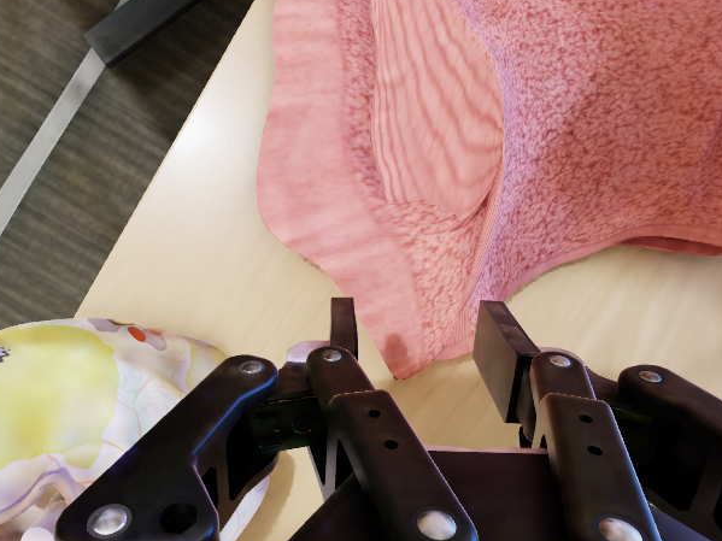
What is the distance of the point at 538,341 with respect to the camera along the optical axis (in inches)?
12.82

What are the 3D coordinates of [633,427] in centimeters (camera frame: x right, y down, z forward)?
(6.2, 3.6, 12.4)

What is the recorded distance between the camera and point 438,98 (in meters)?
0.267

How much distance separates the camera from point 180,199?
0.994 feet

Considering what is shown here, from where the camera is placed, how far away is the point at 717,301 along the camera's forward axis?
1.097 feet

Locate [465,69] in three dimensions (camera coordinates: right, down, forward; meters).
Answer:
(0.049, -0.094, 0.252)

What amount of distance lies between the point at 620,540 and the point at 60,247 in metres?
1.129

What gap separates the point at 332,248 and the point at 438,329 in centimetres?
6.7

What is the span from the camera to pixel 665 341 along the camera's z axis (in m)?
0.333

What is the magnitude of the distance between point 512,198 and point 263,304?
0.151 metres

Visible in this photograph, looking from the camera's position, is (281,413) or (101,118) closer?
(281,413)

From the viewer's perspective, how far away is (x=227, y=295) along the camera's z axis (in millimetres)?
308

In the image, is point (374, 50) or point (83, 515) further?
point (374, 50)

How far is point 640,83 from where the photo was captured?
290 mm

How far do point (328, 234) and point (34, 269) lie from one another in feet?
3.159

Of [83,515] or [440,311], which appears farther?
[440,311]

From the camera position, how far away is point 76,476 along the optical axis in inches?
7.75

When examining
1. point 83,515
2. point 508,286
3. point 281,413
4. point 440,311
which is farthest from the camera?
point 508,286

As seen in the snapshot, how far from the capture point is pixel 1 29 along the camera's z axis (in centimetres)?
98.1

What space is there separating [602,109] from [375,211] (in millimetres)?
129

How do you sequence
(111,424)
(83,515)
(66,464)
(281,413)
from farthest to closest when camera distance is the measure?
1. (111,424)
2. (66,464)
3. (281,413)
4. (83,515)

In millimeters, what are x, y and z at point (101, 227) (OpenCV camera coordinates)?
(-511, -85, 1014)

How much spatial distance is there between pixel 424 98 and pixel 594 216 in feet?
0.383
